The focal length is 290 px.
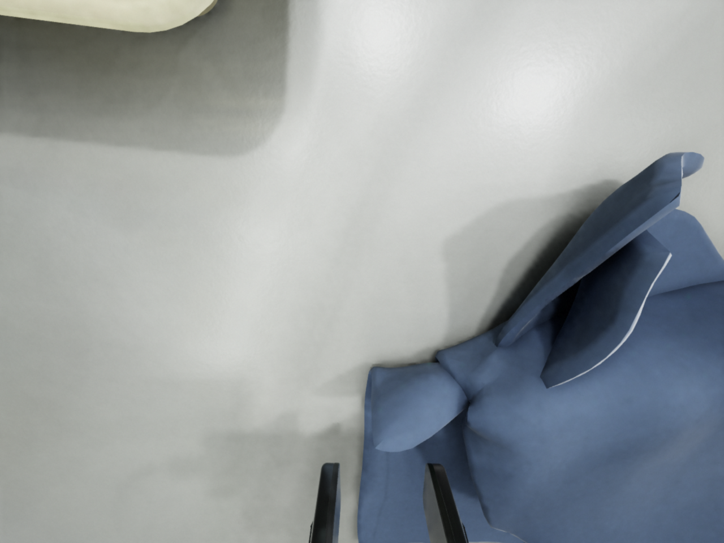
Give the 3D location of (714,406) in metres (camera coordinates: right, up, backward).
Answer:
(0.115, -0.044, -0.094)

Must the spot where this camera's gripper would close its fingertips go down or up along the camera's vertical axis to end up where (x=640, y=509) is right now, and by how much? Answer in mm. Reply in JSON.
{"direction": "down", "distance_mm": 18}

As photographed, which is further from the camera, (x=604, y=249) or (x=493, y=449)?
(x=493, y=449)

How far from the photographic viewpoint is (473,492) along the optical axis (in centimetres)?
16.4

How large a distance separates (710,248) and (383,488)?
19.2 centimetres

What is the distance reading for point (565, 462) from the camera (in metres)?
0.106

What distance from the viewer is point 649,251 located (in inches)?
2.91

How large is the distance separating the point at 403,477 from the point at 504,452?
0.271 feet

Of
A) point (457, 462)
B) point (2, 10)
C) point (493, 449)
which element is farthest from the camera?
point (457, 462)

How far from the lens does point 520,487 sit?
113mm

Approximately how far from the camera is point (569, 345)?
10.0 centimetres

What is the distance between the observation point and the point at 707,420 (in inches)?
3.78

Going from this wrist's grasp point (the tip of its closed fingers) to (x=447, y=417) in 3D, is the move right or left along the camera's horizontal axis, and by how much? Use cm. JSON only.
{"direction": "right", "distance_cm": 2.5}

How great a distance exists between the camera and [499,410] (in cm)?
10.3

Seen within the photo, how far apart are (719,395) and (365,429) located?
0.138m

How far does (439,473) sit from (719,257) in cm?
13.8

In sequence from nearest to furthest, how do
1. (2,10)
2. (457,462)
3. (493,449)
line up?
(2,10)
(493,449)
(457,462)

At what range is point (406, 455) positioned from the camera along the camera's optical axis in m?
0.161

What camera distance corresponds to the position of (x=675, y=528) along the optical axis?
0.125 metres

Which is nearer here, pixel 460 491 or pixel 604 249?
pixel 604 249

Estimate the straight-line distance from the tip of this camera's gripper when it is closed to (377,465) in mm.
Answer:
57

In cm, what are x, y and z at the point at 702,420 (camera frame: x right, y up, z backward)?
(11.3, -5.0, -9.5)

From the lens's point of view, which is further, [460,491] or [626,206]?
[460,491]

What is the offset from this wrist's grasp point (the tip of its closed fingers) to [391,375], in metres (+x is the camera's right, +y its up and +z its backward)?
(0.006, 0.034, -0.018)

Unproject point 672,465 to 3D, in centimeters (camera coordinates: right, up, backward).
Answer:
(11.9, -7.4, -11.0)

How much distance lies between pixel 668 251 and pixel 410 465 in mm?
155

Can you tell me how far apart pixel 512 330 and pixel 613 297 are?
3.8 cm
